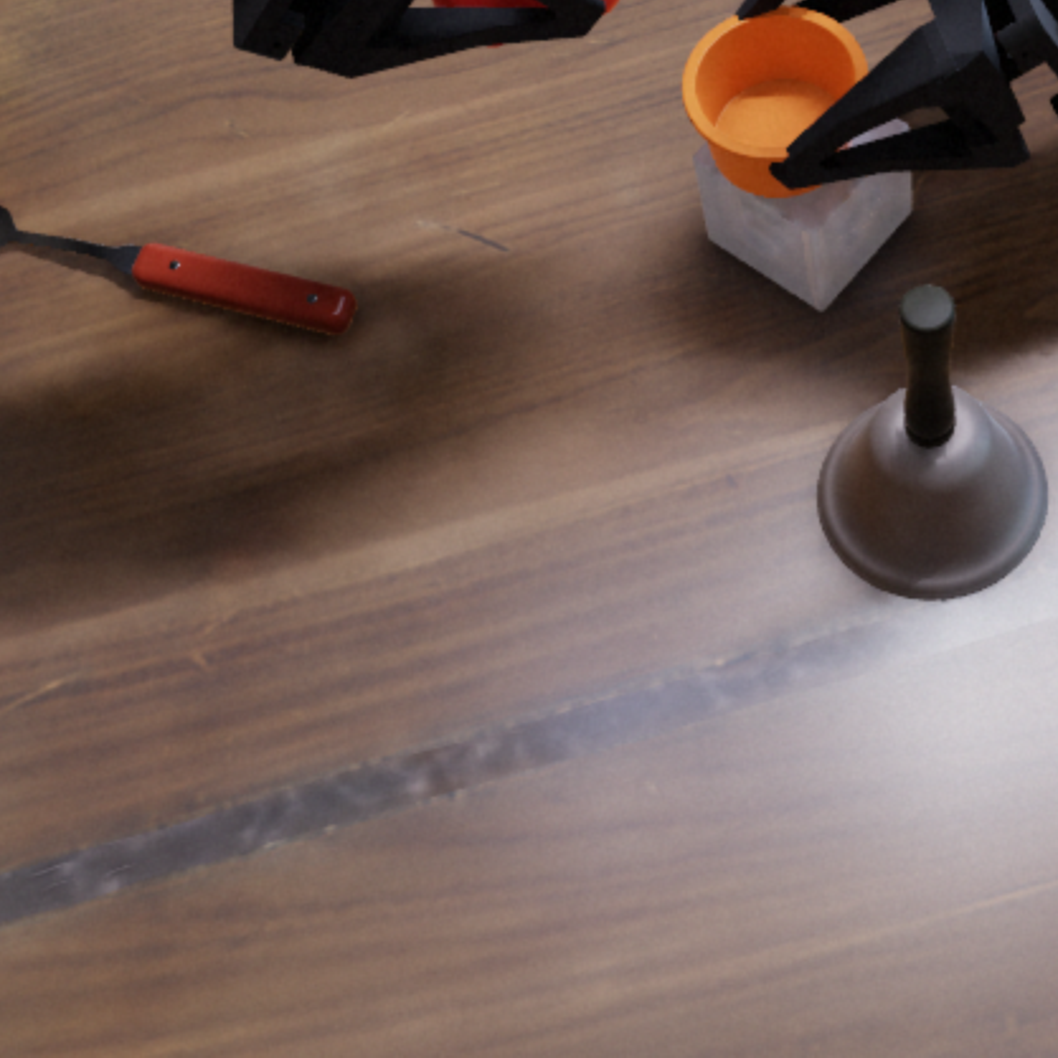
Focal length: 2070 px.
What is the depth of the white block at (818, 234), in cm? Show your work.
Actual size ~ 6.4 cm
Opposite edges: (705, 218), (882, 244)
Apparent size = sqrt((882 - 705)**2 + (244 - 218)**2) = 179 px
Depth = focal length * actual size / apparent size = 2070 * 6.4 / 179 = 74.0 cm
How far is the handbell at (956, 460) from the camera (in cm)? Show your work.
Actual size ~ 7.1 cm
Opposite edges: (860, 414), (1047, 505)
Apparent size = sqrt((1047 - 860)**2 + (505 - 414)**2) = 208 px
Depth = focal length * actual size / apparent size = 2070 * 7.1 / 208 = 70.7 cm
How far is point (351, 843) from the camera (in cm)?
67.3
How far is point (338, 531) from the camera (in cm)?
72.2
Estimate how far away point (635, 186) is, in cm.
77.0
